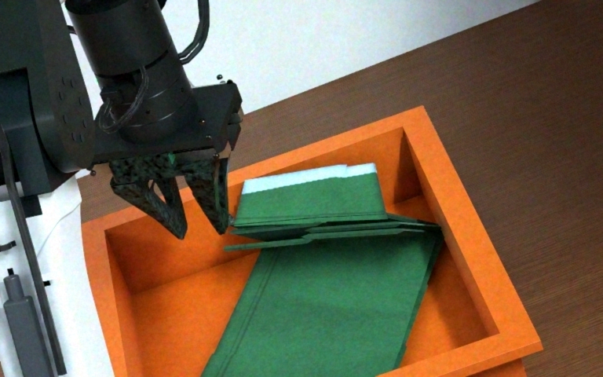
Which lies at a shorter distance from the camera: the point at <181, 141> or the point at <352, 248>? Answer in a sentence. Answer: It looks like the point at <181, 141> is nearer.
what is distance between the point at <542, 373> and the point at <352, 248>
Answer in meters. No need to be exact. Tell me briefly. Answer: ~0.2 meters
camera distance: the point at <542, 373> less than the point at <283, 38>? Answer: Yes
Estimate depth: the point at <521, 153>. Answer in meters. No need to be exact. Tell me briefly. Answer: Approximately 1.6 meters.
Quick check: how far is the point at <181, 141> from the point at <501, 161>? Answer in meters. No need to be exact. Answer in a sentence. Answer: That's roughly 0.4 meters.
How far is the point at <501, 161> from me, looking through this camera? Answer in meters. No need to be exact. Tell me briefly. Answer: 1.6 meters.
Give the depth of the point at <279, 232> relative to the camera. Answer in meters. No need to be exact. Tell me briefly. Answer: Roughly 1.5 meters from the viewpoint.
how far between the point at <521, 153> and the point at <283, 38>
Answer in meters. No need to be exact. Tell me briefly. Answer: Approximately 0.3 meters.
